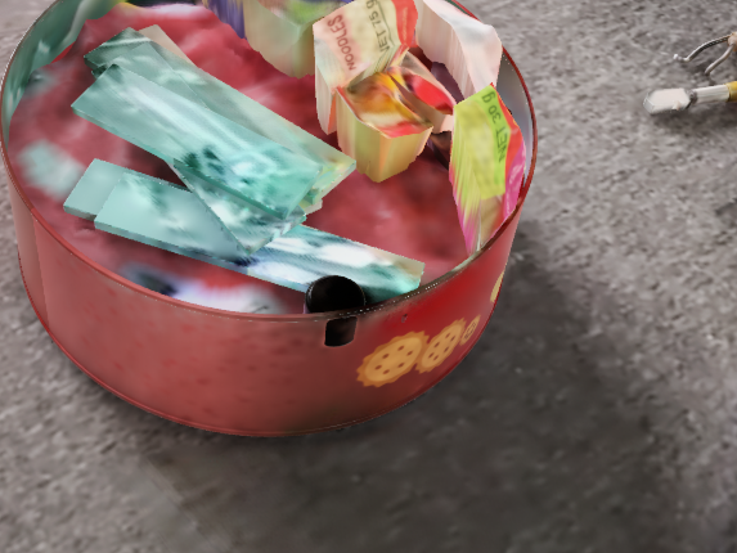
Looking at the yellow glass cutter near (736, 93) and the snack wrapper near (479, 121), the one further back is the yellow glass cutter.
The estimated distance from the translucent teal strip near (310, 248) to the yellow glass cutter near (736, 93) is 31 cm.
Comparing how far the white snack packet near (449, 43) and the round red tin near (291, 358) are from the camera, the farther is the white snack packet.
In camera coordinates, the translucent teal strip near (310, 248) has a depth of 50 cm.
The camera sees the spot at (615, 472) at a depth of 54 cm.
